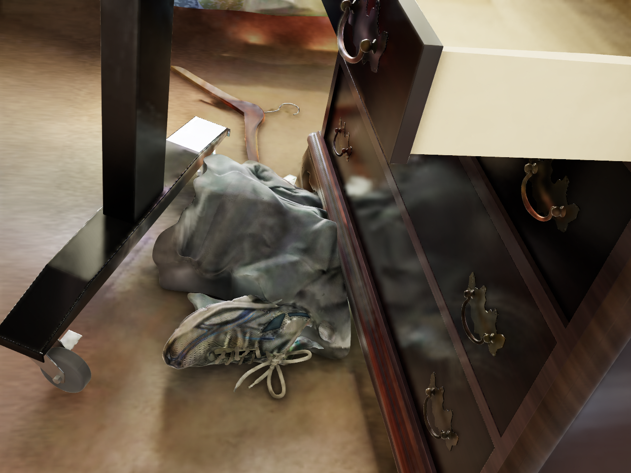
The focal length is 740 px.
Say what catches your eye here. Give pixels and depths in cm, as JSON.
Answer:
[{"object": "grey cloth", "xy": [295, 241], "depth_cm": 118.1}, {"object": "dresser drawer", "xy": [474, 262], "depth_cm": 79.9}, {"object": "wooden clothes hanger", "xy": [252, 124], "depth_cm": 163.9}, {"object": "sneaker", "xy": [209, 340], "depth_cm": 108.1}]

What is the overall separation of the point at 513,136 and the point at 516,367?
11.97 inches

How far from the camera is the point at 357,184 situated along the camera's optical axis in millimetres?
1227

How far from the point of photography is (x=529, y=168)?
0.68m

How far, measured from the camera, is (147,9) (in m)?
0.95

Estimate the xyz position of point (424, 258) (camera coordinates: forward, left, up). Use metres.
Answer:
(0.933, -0.138, -0.028)

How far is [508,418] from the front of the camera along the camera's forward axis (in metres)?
0.73

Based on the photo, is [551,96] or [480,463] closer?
[551,96]

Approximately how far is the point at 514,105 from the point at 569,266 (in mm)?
222

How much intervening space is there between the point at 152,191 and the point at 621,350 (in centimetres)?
80.4

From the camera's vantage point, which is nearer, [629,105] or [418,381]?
[629,105]

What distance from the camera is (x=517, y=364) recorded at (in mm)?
711

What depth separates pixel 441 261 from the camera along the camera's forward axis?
0.88m

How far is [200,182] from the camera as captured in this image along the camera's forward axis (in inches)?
47.42

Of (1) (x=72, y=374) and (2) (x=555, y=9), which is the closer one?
(2) (x=555, y=9)

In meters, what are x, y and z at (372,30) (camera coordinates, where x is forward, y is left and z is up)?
(0.504, -0.039, 0.141)

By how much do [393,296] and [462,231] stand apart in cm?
25.0

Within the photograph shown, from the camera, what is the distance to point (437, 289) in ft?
2.93
